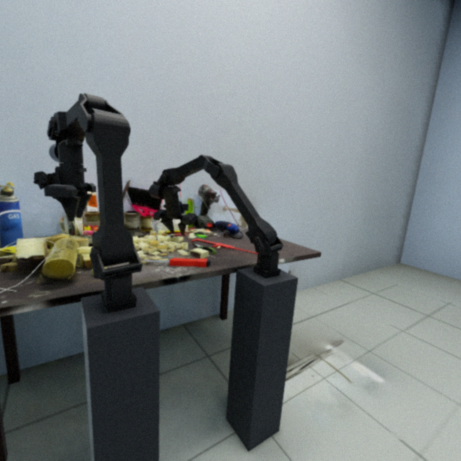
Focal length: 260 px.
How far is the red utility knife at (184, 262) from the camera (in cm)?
83.6
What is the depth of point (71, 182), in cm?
69.5
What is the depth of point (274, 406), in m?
0.89
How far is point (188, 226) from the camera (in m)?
1.38
